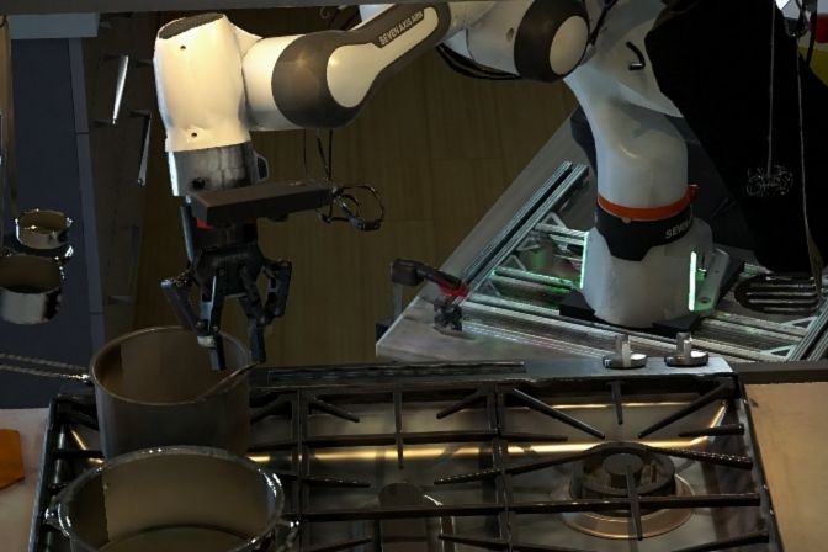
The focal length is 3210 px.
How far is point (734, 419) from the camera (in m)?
3.566
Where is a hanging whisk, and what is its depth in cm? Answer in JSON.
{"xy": [769, 149], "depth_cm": 310.3}
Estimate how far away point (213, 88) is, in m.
3.227
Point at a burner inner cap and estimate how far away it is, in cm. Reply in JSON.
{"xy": [617, 463], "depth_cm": 347.7}
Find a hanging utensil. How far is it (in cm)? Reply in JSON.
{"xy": [743, 285], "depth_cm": 301.0}
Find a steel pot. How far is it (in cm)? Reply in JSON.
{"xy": [159, 504], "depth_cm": 330.5}
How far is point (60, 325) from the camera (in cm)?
485.8
